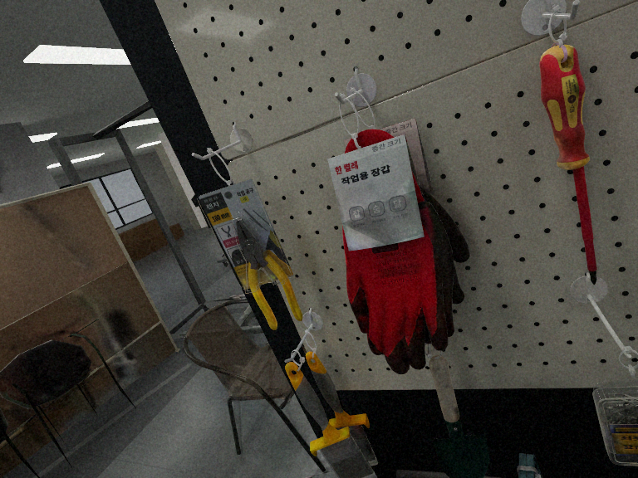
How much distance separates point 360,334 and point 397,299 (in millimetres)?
185

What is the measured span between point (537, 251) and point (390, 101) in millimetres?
232

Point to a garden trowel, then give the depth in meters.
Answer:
(461, 456), 0.457 meters

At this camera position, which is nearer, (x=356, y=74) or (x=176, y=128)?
(x=356, y=74)

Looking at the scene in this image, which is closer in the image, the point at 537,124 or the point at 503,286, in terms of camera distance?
the point at 537,124

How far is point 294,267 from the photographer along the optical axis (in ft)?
1.730

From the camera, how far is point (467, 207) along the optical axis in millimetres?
406

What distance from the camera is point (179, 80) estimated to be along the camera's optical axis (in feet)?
1.704

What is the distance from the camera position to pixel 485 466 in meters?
0.465

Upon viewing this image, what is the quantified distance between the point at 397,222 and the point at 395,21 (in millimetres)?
205

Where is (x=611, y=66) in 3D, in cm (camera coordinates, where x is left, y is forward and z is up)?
(-25.6, 31.7, 15.1)

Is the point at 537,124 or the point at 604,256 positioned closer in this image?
the point at 537,124

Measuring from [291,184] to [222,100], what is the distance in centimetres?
13.9

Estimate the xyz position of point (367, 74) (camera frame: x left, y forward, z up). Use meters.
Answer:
(-0.053, 0.390, 0.178)

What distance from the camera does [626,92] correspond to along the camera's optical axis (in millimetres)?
319

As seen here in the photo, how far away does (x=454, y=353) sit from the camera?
0.486 metres

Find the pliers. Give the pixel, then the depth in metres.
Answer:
(257,250), 0.433 metres

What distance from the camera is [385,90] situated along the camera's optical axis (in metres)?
0.390

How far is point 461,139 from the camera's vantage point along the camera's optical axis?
1.251 feet
